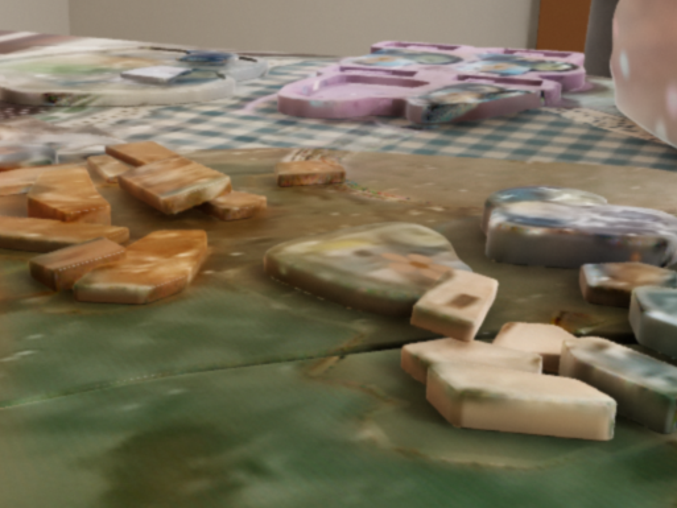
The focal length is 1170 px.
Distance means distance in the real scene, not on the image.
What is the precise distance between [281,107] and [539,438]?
0.930ft

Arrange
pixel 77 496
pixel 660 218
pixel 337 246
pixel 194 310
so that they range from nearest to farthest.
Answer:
1. pixel 77 496
2. pixel 194 310
3. pixel 337 246
4. pixel 660 218

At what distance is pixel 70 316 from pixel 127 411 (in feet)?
0.154

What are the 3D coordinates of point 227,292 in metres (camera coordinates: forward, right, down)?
(0.255, -0.024, 0.008)

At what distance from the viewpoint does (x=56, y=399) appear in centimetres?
20.2

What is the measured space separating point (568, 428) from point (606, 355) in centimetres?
2.2

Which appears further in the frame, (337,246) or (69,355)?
(337,246)

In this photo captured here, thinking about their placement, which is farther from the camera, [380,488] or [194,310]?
[194,310]

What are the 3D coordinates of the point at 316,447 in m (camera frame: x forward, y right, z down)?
(0.189, -0.004, 0.032)

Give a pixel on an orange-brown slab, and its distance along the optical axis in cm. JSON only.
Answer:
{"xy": [156, 252], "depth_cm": 26.6}

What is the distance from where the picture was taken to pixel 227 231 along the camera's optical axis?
297 millimetres

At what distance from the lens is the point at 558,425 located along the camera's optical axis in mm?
194

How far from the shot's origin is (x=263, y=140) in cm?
41.9

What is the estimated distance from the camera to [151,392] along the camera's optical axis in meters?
0.206

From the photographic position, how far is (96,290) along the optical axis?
0.802 ft

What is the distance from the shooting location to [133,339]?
228 mm

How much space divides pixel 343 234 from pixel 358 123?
17.8cm

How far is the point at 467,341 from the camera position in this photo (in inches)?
8.64
